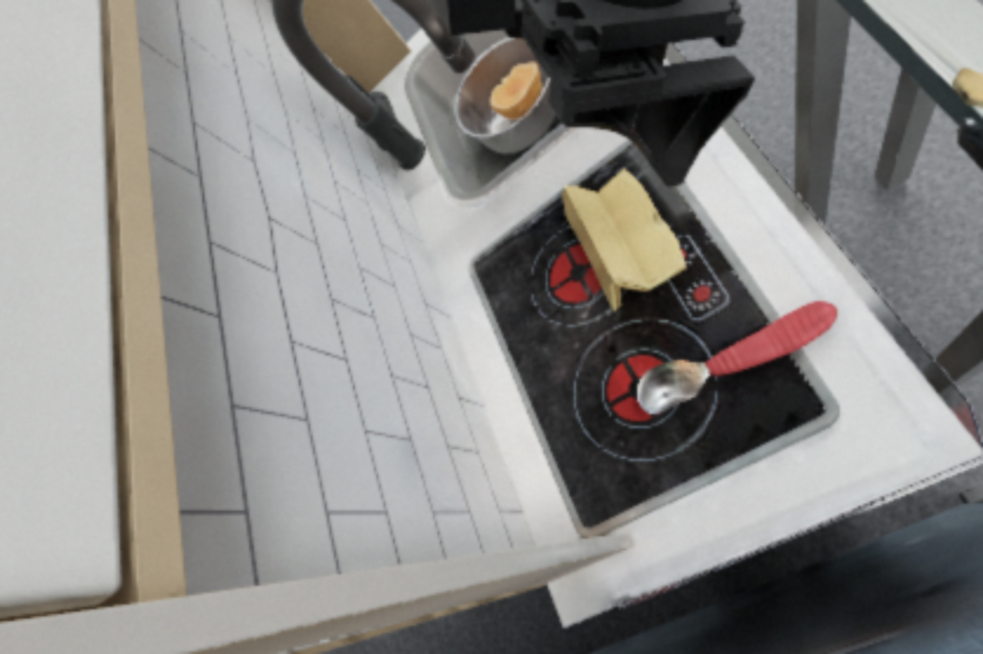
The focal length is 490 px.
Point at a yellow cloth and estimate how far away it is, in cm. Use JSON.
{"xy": [645, 252], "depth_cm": 37.2}
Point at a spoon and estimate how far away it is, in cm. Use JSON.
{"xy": [664, 391], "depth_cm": 34.4}
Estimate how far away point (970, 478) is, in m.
0.76
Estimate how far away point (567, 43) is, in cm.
20.9
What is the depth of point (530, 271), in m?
0.43
